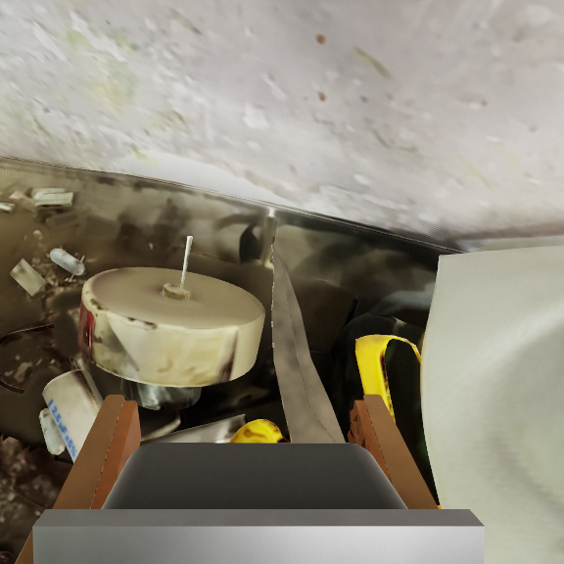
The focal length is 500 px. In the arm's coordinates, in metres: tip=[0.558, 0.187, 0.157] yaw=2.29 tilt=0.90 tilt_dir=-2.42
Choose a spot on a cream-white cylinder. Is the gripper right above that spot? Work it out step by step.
Cream-white cylinder: at (161, 335)
Where the gripper would land: (241, 466)
Offset right in the image ≈ -0.038 m
Offset up in the image ≈ 0.054 m
Image right, in the arm's axes = (cos(yaw), sin(yaw)) = (cos(2.29), sin(2.29)) = (-0.659, 0.752)
Image up, in the arm's axes = (-sin(yaw), cos(yaw)) = (-0.752, -0.659)
Move = offset right * image right + offset up * image up = -0.038 * (-0.659, 0.752) + 0.054 * (-0.752, -0.659) = (-0.016, -0.064) m
Target = tip + move = (0.558, 0.187) + (-0.016, -0.064) = (0.542, 0.123) m
Distance to move = sqrt((-0.016)^2 + (-0.064)^2) = 0.066 m
Lined up (within 0.02 m)? 0.066 >= 0.02, so no
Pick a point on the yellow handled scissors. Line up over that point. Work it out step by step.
Yellow handled scissors: at (287, 333)
Where the gripper would land: (241, 466)
Offset right in the image ≈ 0.025 m
Offset up in the image ≈ 0.067 m
Image right, in the arm's axes = (cos(yaw), sin(yaw)) = (cos(2.29), sin(2.29)) = (-0.659, 0.752)
Image up, in the arm's axes = (-sin(yaw), cos(yaw)) = (-0.752, -0.659)
Move = offset right * image right + offset up * image up = 0.025 * (-0.659, 0.752) + 0.067 * (-0.752, -0.659) = (-0.067, -0.025) m
Target = tip + move = (0.558, 0.187) + (-0.067, -0.025) = (0.491, 0.162) m
Distance to move = sqrt((-0.067)^2 + (-0.025)^2) = 0.072 m
Lined up before moving (within 0.02 m)? 0.072 >= 0.02, so no
